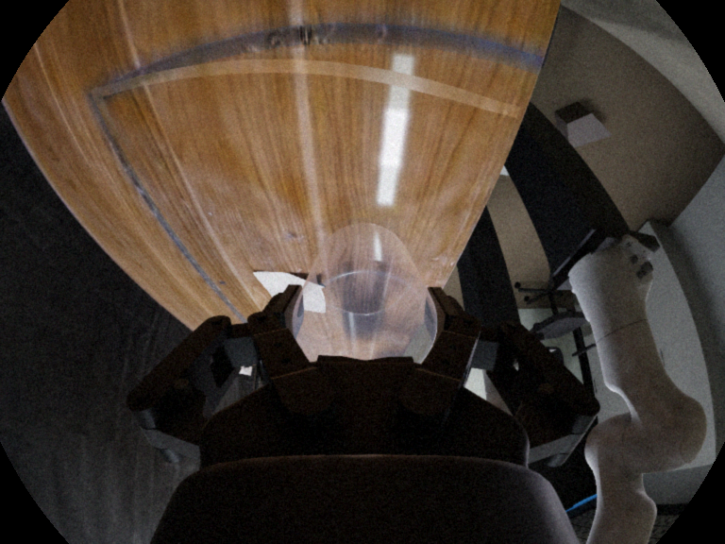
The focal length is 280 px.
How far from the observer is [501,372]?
3.97 inches

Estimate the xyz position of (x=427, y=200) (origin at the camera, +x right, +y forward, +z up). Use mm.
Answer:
(80, 327, 88)

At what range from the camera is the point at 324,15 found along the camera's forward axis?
151 mm

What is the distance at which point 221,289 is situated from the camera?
1.778 ft

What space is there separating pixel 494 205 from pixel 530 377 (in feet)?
5.24

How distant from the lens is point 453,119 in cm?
23.1

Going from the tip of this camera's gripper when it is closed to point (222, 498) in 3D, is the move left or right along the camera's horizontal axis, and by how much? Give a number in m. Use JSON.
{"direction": "left", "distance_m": 0.016}

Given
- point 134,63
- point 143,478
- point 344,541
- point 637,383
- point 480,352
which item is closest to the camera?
point 344,541

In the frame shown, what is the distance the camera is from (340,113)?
233 mm

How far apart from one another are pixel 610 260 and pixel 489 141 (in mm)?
315

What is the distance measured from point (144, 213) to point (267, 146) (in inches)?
10.33

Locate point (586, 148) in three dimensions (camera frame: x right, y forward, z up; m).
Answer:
(1.184, 1.012, 0.650)

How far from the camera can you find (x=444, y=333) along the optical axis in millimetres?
87

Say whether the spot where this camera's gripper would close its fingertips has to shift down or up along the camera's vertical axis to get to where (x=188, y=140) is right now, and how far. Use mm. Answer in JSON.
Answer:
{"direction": "up", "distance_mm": 166}

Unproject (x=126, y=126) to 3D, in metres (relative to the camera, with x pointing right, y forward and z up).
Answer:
(-0.281, 0.210, 0.174)

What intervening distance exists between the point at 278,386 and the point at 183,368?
0.124 ft

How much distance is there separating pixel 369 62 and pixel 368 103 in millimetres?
41

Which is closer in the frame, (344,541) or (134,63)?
(344,541)

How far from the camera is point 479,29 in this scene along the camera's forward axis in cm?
15.1

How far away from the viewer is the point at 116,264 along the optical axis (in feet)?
1.58

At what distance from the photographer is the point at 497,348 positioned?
98 mm

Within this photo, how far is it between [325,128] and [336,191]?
85 millimetres

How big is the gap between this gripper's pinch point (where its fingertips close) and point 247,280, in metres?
0.42

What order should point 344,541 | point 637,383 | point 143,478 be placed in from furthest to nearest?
point 143,478
point 637,383
point 344,541

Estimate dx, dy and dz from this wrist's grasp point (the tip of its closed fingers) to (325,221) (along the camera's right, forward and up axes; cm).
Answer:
(-5.1, 21.3, 8.5)

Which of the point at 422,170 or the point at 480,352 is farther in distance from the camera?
the point at 422,170

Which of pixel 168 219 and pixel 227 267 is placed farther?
pixel 227 267
